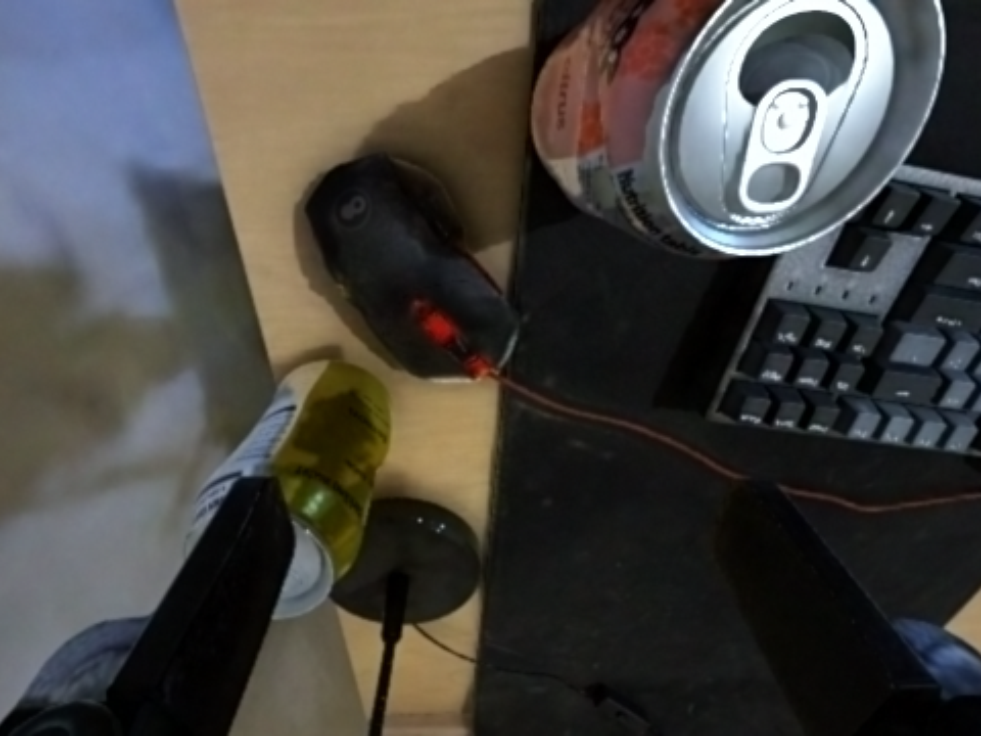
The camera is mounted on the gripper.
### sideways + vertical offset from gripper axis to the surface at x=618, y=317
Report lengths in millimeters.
In the gripper frame, pointing the fingers straight at the surface at x=618, y=317 calls for a shift of 72 mm right and 27 mm down.

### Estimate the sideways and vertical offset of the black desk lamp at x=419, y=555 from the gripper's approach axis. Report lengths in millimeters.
The gripper should go 40 mm left and 191 mm down.

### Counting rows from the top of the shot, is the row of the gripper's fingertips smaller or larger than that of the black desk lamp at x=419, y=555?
The row number is smaller for the gripper's fingertips.

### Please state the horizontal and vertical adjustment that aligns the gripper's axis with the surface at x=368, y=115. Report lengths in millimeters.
The sideways and vertical offset from the gripper's axis to the surface at x=368, y=115 is 50 mm left and 67 mm up.

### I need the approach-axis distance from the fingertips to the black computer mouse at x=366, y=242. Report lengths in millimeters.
107 mm ahead.

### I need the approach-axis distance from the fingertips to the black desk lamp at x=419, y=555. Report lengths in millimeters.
124 mm ahead.

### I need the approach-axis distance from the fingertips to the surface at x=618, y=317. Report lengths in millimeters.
143 mm ahead.

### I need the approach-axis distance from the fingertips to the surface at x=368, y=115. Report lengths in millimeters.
146 mm ahead.

